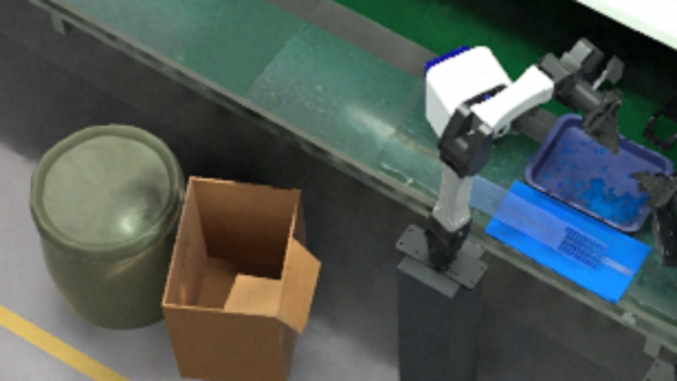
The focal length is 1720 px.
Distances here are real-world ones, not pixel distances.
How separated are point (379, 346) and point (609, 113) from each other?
3.803 ft

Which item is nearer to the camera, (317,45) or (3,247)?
(317,45)

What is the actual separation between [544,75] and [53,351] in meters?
1.65

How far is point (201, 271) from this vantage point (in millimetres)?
4531

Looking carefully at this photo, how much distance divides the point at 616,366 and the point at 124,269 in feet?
4.16

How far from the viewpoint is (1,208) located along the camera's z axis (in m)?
4.71

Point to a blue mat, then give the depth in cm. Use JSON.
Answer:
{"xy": [550, 230], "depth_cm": 377.3}

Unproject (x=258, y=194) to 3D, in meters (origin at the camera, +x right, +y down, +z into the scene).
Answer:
(-0.198, 0.010, 4.285)

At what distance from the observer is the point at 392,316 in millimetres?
4501

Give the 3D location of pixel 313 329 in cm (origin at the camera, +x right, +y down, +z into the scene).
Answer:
(-6.4, 35.7, 448.7)

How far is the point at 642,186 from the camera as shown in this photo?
3638 millimetres

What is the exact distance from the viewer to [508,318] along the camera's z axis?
4488 millimetres

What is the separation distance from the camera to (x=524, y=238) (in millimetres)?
3765

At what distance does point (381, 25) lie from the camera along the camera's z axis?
13.415 ft

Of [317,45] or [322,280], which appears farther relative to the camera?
[322,280]

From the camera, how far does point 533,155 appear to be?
3.88 meters

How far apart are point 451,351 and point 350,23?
0.81m
